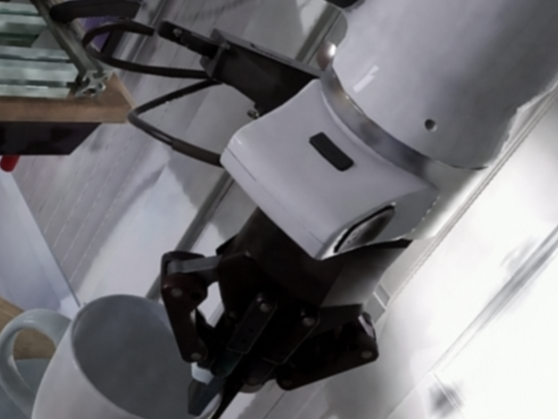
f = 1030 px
Range to the spot at pixel column 79, row 124? Answer in inches. Return JSON. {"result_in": 44.6}
How far away from the viewer does the white mug at column 117, row 375 sit? Answer in inches. Return JSON. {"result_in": 24.9}
For the spot at pixel column 191, row 204 and the spot at pixel column 90, row 236, which is farther from the camera? Return JSON. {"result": "spot at pixel column 90, row 236"}
Between the spot at pixel column 48, row 61 and the spot at pixel column 166, row 33, what's closest to the camera? Return JSON. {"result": "spot at pixel column 166, row 33"}
Distance of the spot at pixel column 125, row 350 from the lens? Answer in inches. Return JSON. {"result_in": 24.5}
What's the spatial distance between the white mug at column 117, row 375 and the spot at pixel column 79, row 124? Answer in inches. Return JSON. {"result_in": 21.7}
Distance of the spot at pixel column 48, row 61 relative to the spot at pixel column 95, row 111? Answer in inches. Return JSON. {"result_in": 3.1}
